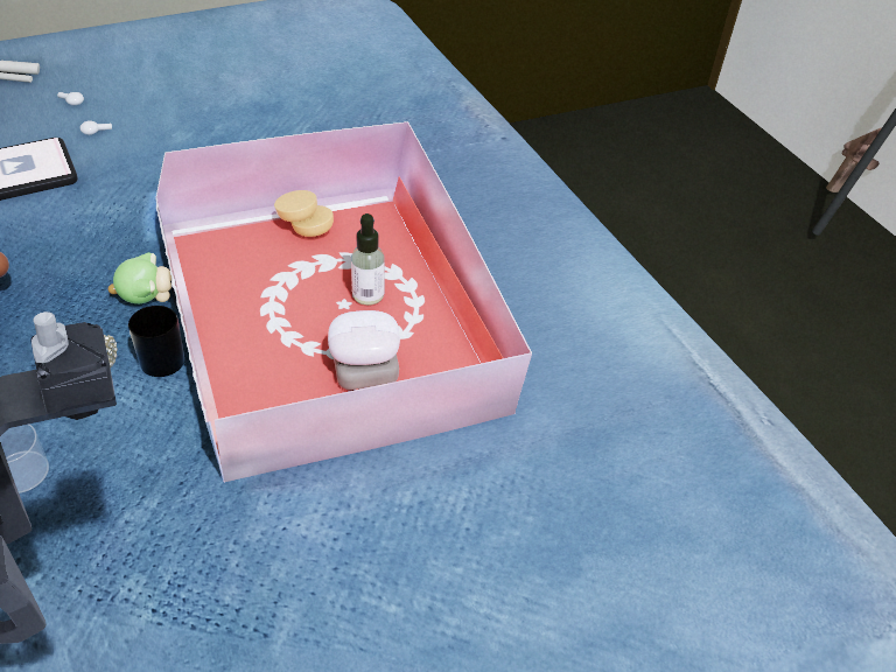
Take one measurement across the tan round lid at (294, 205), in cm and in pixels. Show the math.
Physical span: about 3.8 cm
Opposite edges: (274, 205), (317, 205)
Span in pixels = 317 - 274 = 43 px
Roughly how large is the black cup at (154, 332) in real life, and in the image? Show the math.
Physical span: about 5.5 cm
Opposite edges: (148, 307), (166, 376)
Span in pixels = sqrt((166 - 148)^2 + (376 - 307)^2) = 71 px
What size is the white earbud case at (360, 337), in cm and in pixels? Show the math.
Physical span: about 5.4 cm
Opposite edges: (328, 337), (400, 337)
Span in pixels = 400 - 328 = 72 px
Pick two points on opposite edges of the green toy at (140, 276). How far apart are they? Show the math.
Physical span: about 4.0 cm
Opposite edges: (140, 255), (140, 303)
Span in pixels = 303 - 255 = 48 px
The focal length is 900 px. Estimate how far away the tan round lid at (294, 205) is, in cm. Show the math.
Depth = focal length * physical span / span in pixels = 900 * 3.8 / 43 = 79.5 cm
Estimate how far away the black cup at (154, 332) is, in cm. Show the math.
Depth = focal length * physical span / span in pixels = 900 * 5.5 / 71 = 69.7 cm
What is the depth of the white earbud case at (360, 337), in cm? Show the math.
Depth = focal length * physical span / span in pixels = 900 * 5.4 / 72 = 67.5 cm
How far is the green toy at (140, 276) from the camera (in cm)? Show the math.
Depth = focal length * physical span / span in pixels = 900 * 4.0 / 48 = 75.0 cm
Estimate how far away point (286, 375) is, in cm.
69.6
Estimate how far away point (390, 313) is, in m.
0.75
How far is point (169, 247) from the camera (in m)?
0.80
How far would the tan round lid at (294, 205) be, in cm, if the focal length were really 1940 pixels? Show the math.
Depth = focal length * physical span / span in pixels = 1940 * 3.8 / 43 = 171.4 cm
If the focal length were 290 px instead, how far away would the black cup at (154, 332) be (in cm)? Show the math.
Depth = focal length * physical span / span in pixels = 290 * 5.5 / 71 = 22.5 cm
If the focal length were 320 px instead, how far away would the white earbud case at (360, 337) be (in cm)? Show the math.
Depth = focal length * physical span / span in pixels = 320 * 5.4 / 72 = 24.0 cm
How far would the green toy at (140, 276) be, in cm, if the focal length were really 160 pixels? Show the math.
Depth = focal length * physical span / span in pixels = 160 * 4.0 / 48 = 13.3 cm
